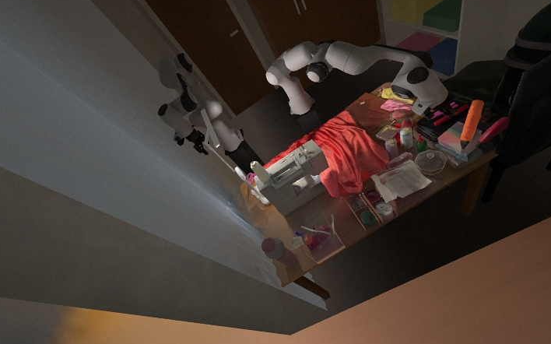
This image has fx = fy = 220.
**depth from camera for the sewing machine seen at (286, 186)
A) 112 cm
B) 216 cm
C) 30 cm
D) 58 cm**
A) 112 cm

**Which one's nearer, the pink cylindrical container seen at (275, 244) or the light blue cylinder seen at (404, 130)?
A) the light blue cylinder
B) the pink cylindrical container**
B) the pink cylindrical container

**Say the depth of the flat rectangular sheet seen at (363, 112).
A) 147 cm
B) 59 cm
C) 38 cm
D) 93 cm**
A) 147 cm

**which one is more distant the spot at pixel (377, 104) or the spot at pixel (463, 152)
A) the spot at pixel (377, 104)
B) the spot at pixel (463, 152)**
A) the spot at pixel (377, 104)

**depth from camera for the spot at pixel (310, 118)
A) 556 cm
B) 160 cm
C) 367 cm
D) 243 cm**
B) 160 cm

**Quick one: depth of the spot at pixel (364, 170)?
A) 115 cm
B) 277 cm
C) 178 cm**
A) 115 cm

